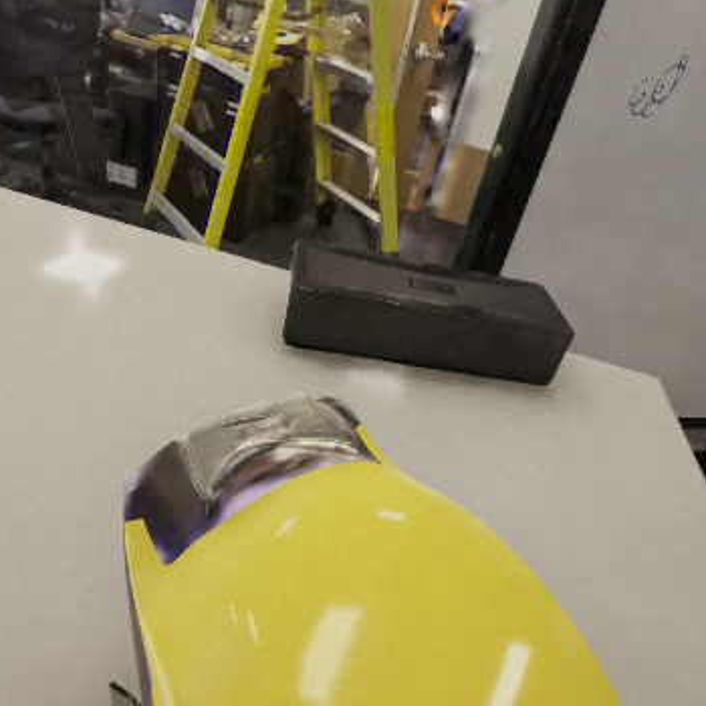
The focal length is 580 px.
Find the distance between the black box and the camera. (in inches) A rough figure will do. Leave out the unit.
9

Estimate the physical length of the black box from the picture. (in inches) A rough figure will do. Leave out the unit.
5

